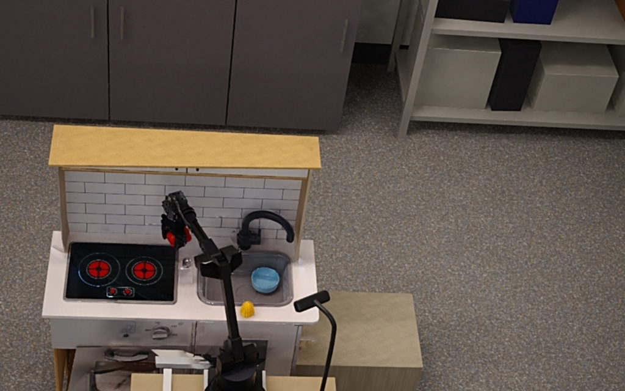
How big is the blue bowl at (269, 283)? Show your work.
Actual size ≈ 7.7 cm
Edges: (251, 279), (278, 279)
Size in pixels = 278 - 251 = 27 px
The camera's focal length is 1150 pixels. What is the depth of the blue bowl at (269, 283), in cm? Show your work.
Depth = focal length * actual size / size in pixels = 1150 * 7.7 / 27 = 328.0 cm
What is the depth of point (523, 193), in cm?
432.0
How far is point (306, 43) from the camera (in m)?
4.058
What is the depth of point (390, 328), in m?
3.472
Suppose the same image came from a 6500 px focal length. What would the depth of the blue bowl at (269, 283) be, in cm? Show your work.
Depth = focal length * actual size / size in pixels = 6500 * 7.7 / 27 = 1853.7 cm
